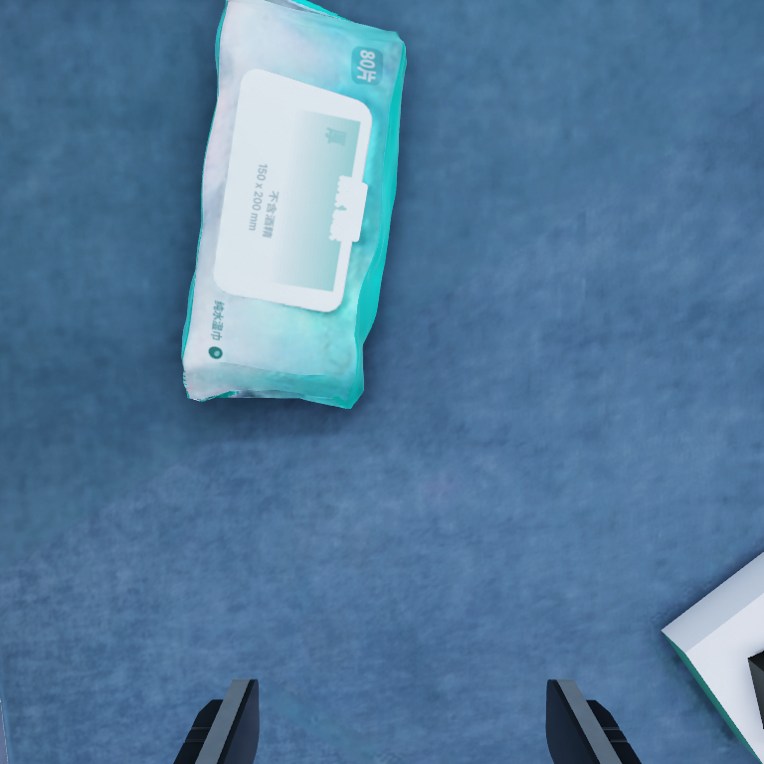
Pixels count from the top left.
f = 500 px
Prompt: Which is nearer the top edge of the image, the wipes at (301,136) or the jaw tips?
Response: The wipes at (301,136) is closer to the top edge than the jaw tips.

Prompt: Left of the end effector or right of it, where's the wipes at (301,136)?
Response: The wipes at (301,136)? left.

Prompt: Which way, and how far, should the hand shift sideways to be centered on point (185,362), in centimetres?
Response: Looks like 10.4 centimetres to the left.

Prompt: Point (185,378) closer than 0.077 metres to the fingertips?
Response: No.

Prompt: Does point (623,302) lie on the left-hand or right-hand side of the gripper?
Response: Right, that's it.

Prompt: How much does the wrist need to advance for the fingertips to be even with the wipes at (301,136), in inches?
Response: Estimated 4.0 inches.

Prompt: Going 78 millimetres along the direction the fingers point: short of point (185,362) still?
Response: Yes.

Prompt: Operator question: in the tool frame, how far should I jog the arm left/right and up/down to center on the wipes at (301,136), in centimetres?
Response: It's 4.5 centimetres to the left and 20.7 centimetres up.

